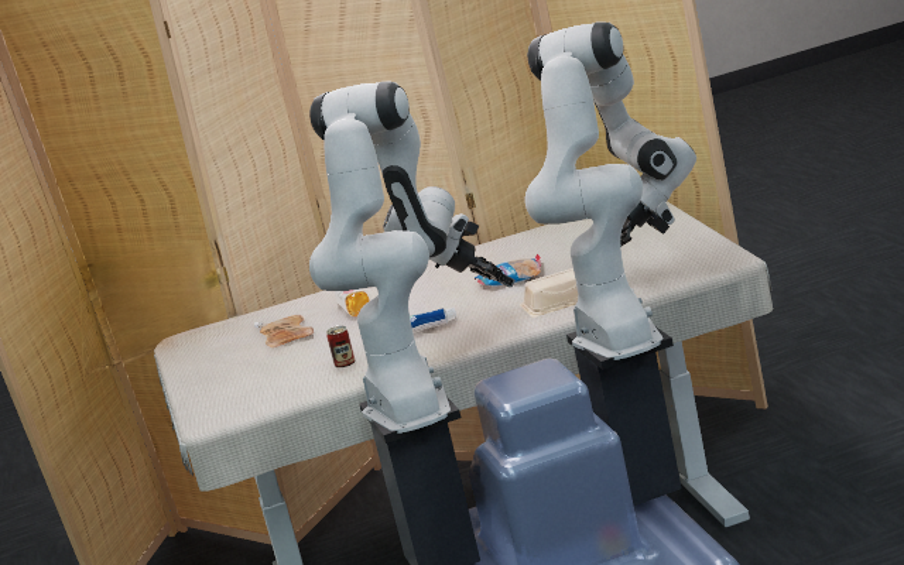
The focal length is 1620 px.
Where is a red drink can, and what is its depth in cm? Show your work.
Position in the image: (336, 348)
Edges: (335, 326), (345, 367)
Apparent span = √((345 - 335)² + (367 - 326)²) = 42 px
Real span ≈ 9.9 cm
Distance from the camera = focal length × real span / apparent span = 1620 × 9.9 / 42 = 381.9 cm
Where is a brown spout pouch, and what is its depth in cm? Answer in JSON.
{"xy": [288, 331], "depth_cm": 411.1}
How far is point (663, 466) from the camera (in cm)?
368.9
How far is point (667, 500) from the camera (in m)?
3.69
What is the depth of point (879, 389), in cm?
472.8
